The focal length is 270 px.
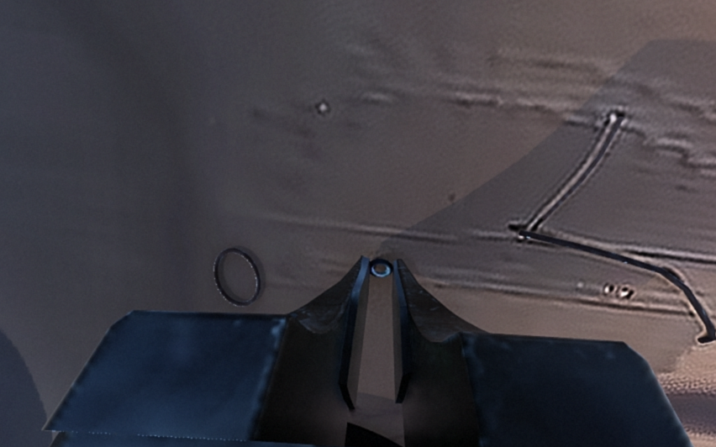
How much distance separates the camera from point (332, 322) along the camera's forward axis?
6.8 centimetres

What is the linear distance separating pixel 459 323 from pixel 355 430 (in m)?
0.151

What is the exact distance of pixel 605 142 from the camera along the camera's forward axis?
0.131 metres

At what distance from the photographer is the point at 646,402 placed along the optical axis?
0.93 inches

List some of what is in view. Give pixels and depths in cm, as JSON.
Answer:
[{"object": "bent wire", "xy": [583, 177], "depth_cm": 13.3}, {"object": "black wire", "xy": [592, 249], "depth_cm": 13.7}, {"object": "thin dark ring", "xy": [222, 291], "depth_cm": 16.2}]

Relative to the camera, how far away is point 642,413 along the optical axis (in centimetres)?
2.3

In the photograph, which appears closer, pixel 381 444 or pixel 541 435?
pixel 541 435

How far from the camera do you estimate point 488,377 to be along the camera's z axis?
0.086 feet

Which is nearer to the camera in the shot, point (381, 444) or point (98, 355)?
point (98, 355)

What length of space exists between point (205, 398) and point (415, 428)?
6.3cm

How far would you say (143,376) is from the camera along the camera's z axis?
0.028 meters

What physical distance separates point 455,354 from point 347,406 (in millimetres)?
90

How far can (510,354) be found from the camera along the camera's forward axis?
27 mm

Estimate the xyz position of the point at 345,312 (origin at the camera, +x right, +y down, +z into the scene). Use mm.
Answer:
(-3, 28, 80)

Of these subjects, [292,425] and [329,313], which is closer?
[292,425]

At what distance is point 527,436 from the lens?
0.075 ft

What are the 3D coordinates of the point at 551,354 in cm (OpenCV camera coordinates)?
(2.1, 1.4, 2.7)
